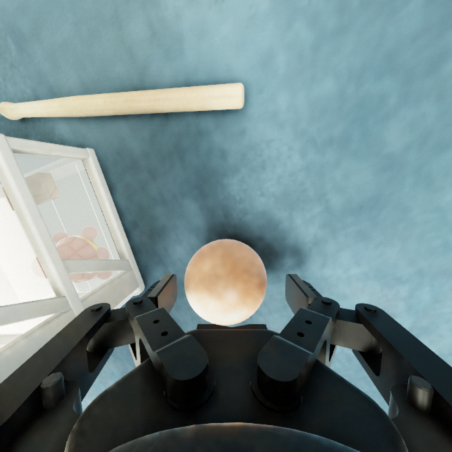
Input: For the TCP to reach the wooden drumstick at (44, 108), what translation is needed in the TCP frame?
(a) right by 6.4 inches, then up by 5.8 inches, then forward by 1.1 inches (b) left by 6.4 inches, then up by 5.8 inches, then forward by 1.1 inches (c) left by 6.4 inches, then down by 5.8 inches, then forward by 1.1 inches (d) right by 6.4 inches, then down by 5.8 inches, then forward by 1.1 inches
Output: (b) left by 6.4 inches, then up by 5.8 inches, then forward by 1.1 inches
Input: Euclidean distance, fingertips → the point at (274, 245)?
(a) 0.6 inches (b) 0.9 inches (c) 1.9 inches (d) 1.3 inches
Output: (c) 1.9 inches
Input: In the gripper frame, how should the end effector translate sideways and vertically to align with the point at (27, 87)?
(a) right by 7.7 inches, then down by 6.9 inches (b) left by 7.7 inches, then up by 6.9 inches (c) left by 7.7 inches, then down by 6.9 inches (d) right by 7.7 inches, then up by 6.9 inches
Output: (b) left by 7.7 inches, then up by 6.9 inches
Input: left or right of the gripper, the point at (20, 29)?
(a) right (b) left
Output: (b) left
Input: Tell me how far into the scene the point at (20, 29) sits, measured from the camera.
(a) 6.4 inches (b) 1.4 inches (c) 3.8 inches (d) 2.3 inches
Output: (a) 6.4 inches
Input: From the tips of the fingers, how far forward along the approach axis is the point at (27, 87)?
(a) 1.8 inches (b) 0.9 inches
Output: (a) 1.8 inches
